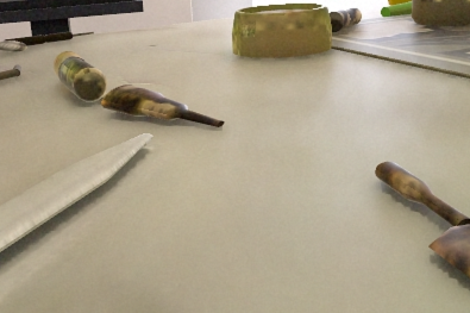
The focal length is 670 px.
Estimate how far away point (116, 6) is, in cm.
73.3
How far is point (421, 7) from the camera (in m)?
0.391
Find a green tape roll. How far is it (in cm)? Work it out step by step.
Position in the image: (311, 38)
Edge pixels: (232, 30), (331, 30)
Span in the image = 331 - 232 = 99 px
Actual span ≈ 5.1 cm
Distance = focal length * actual span / span in the image = 670 * 5.1 / 99 = 34.5 cm
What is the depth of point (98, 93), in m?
0.269
